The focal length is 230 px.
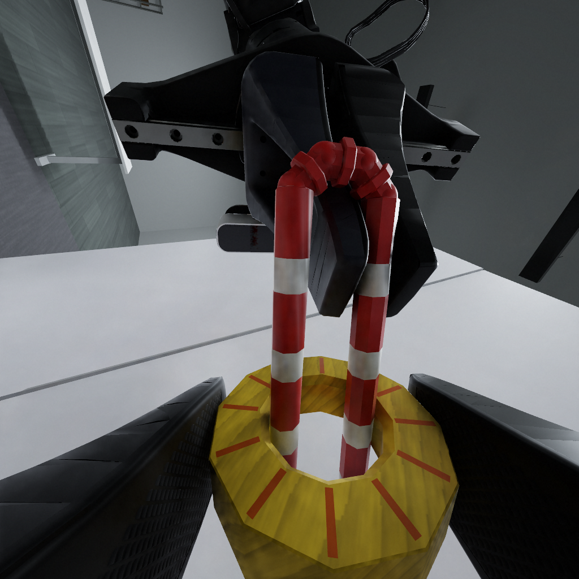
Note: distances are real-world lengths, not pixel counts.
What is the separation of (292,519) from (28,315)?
0.512 metres

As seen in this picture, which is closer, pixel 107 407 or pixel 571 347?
pixel 107 407

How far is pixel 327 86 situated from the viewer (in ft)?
0.299

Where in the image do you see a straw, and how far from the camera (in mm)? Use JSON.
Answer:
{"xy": [286, 273], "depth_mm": 45}

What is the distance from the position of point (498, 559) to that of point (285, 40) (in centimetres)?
14.1

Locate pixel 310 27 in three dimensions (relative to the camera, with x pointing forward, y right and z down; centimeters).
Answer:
(15.6, 1.4, -17.6)

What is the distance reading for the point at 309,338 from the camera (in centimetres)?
35.4

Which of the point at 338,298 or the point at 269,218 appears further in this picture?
the point at 269,218

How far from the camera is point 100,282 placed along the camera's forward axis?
444 millimetres

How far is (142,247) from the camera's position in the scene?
0.586m

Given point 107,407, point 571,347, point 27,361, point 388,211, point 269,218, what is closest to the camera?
point 388,211

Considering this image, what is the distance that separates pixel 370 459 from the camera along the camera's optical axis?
0.218 meters

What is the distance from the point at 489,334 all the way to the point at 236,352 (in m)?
0.405

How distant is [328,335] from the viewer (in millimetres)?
363

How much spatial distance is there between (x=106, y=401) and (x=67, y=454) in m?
0.297

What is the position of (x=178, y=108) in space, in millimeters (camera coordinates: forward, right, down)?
(89, -42, -69)

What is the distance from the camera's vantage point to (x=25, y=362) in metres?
0.287

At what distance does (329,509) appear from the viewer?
3.8 cm
